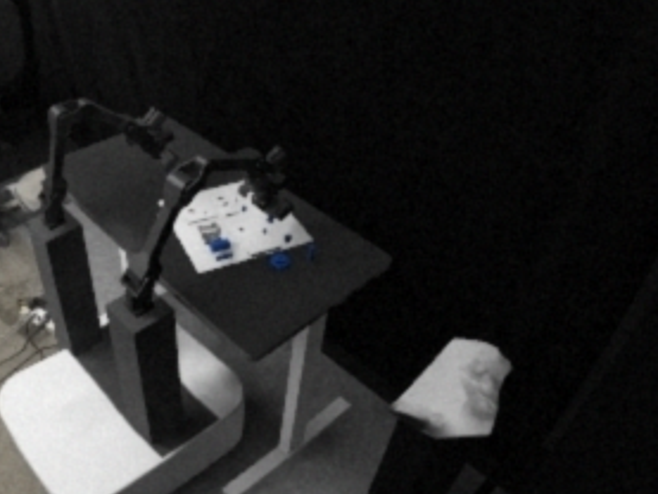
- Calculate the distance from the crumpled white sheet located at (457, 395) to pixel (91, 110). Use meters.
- 1.4 metres
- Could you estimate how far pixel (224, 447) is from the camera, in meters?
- 2.2 metres
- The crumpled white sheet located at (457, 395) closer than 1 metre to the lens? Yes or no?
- no
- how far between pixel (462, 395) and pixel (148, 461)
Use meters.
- 1.0 metres
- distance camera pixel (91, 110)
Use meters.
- 1.7 metres
